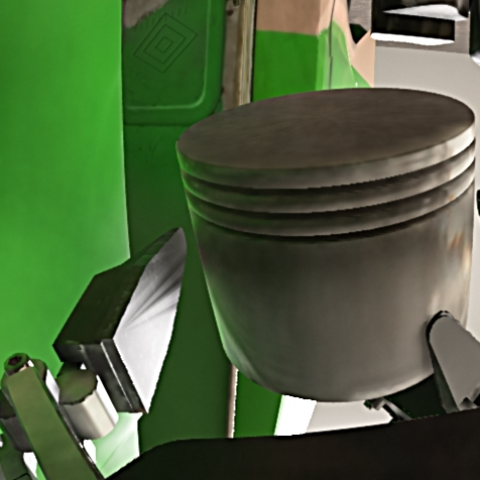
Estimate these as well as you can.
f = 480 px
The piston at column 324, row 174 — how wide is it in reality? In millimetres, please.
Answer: 66
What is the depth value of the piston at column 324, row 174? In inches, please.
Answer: 3.5
